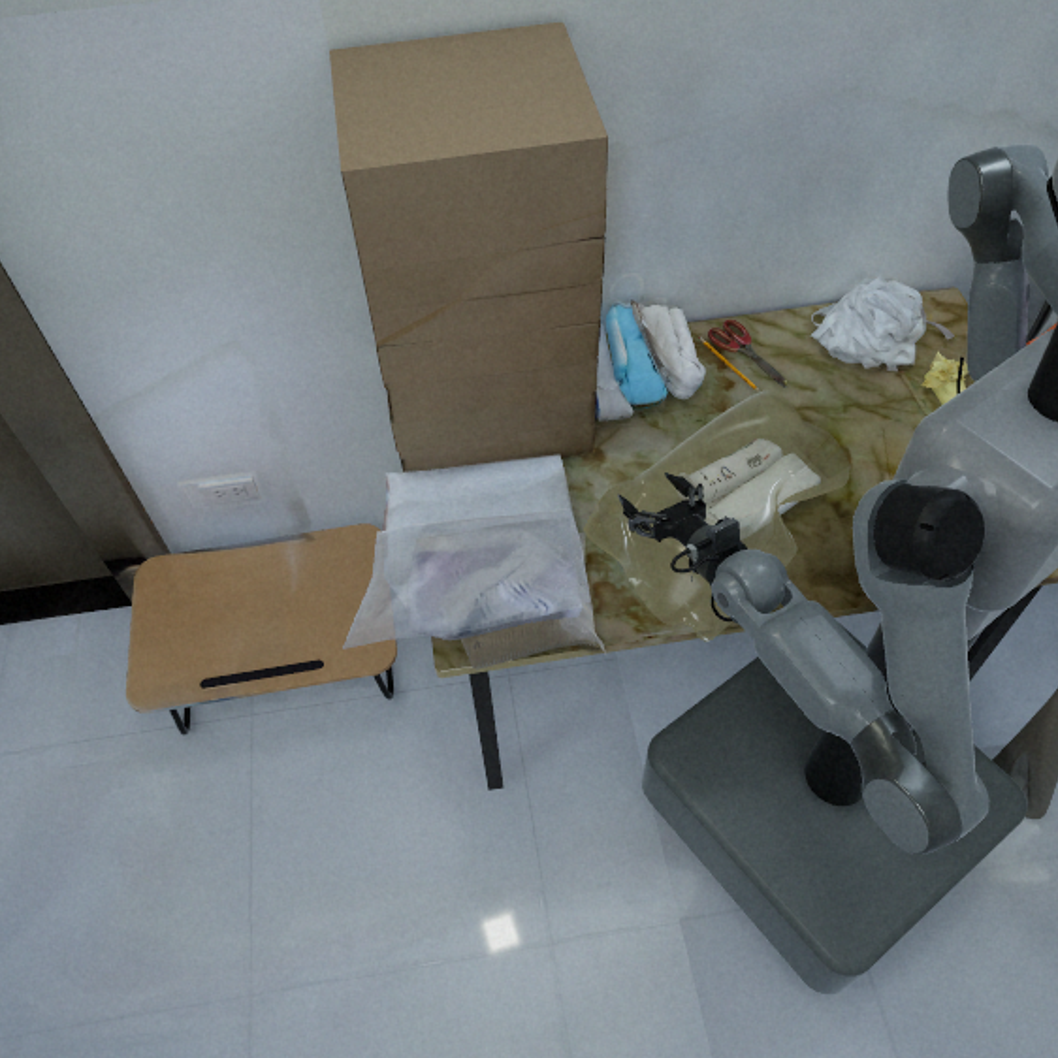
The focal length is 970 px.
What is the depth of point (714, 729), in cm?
206.8
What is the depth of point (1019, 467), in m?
1.05
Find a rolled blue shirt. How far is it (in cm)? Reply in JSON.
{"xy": [624, 341], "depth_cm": 194.0}
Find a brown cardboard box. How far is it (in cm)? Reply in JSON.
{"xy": [492, 110], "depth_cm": 136.3}
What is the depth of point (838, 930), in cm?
182.4
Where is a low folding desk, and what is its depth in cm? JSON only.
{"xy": [224, 622], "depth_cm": 223.3}
